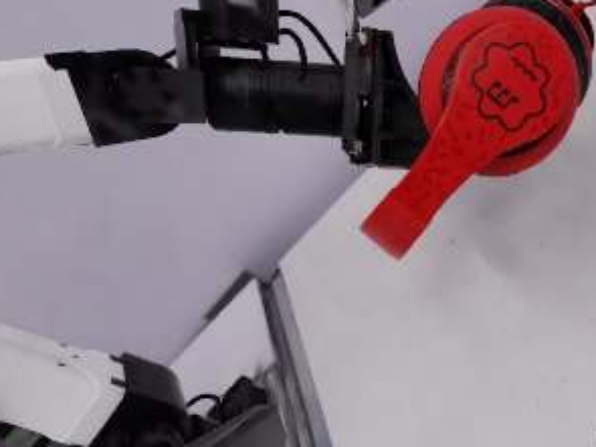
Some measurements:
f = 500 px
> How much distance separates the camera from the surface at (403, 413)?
16.3 inches.
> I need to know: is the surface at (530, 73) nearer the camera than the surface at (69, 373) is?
Yes.
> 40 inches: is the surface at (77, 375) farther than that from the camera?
No.
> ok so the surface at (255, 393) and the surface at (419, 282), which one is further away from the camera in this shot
The surface at (255, 393).
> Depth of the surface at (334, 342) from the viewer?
21.5 inches.
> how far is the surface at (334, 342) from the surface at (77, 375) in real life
9.1 inches.
